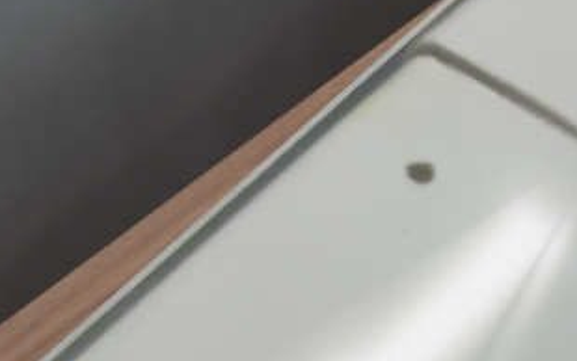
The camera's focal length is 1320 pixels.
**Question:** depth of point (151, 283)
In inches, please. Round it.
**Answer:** 8

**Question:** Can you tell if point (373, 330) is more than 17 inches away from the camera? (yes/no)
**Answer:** No

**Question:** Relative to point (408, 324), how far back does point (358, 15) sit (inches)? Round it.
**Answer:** 28

